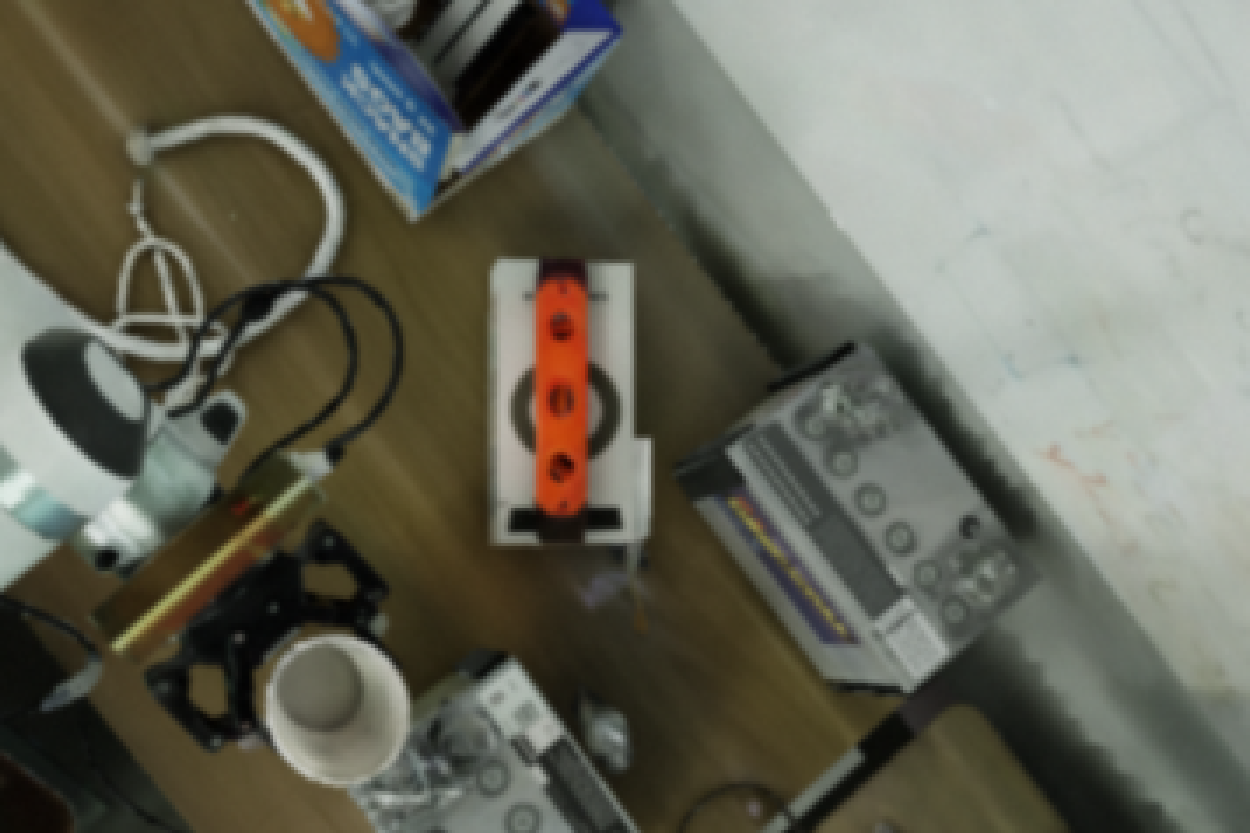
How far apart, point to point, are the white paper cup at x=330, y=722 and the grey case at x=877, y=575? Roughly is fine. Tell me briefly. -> approx 41 centimetres
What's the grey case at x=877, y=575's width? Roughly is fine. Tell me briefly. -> About 24 centimetres across.
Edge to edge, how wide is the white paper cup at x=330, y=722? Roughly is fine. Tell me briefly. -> Around 9 centimetres, I'd say.
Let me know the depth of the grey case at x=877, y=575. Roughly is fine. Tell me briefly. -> Close to 125 centimetres.
